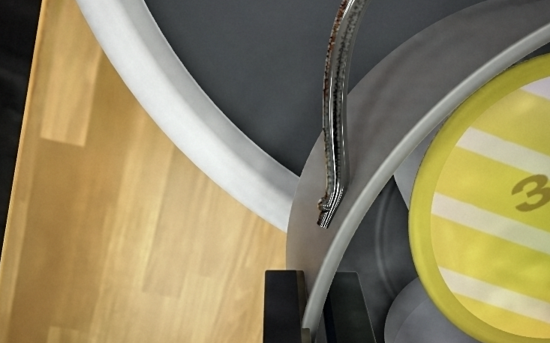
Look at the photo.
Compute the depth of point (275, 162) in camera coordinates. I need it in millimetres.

About 187 millimetres.

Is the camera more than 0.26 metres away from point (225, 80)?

no

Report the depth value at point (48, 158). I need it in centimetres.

It's about 37.8 centimetres away.

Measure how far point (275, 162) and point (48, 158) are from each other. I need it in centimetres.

Estimated: 23.8 centimetres.

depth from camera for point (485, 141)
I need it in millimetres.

It's about 91 millimetres away.

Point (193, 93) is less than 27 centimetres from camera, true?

yes

